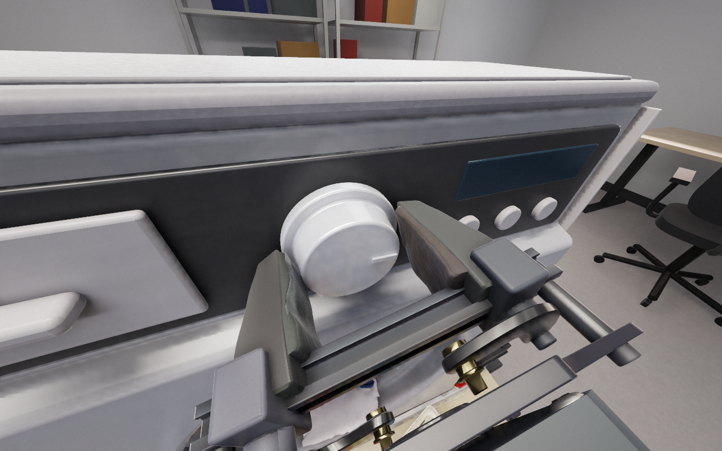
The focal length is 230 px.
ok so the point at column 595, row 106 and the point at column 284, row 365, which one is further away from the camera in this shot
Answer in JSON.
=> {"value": "point at column 595, row 106"}
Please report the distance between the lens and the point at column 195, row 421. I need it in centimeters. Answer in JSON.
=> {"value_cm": 12.5}
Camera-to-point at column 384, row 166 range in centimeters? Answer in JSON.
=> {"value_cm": 8.7}
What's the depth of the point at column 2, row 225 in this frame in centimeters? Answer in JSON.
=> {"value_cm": 5.7}
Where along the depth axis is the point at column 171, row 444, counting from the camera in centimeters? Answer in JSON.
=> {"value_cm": 13.1}
